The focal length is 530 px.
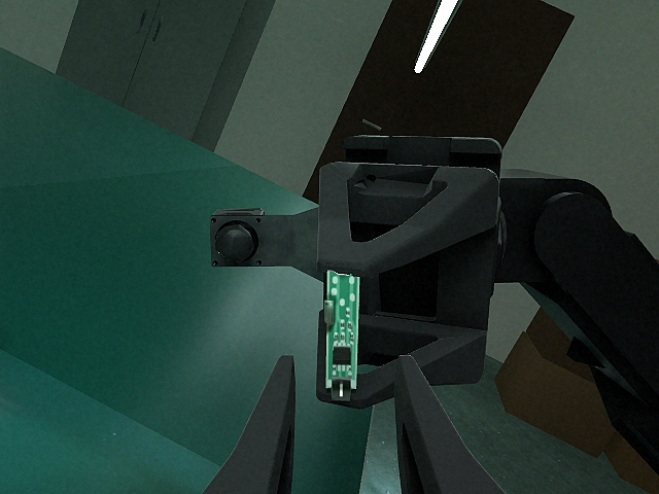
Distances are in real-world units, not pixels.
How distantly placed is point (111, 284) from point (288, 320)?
0.197 metres

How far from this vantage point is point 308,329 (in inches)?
23.88

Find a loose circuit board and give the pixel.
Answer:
(338, 359)

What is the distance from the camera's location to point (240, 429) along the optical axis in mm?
386

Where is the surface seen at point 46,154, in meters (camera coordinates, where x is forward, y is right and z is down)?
(0.766, -0.407, -0.133)

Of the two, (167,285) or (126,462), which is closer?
(126,462)

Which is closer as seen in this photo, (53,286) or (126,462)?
(126,462)

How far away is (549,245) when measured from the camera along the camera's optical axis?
281 mm

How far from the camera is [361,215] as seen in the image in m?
0.197

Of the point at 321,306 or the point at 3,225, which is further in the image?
the point at 321,306

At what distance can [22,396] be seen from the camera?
0.322 m

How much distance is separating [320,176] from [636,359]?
0.225 m

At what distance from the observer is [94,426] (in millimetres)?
325

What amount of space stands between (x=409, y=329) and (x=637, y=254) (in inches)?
6.43

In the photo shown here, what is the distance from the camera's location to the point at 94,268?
51.4cm

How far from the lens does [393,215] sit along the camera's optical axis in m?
0.193

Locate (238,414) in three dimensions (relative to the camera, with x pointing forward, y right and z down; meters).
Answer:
(0.402, -0.069, 0.126)

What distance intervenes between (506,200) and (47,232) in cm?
45.9
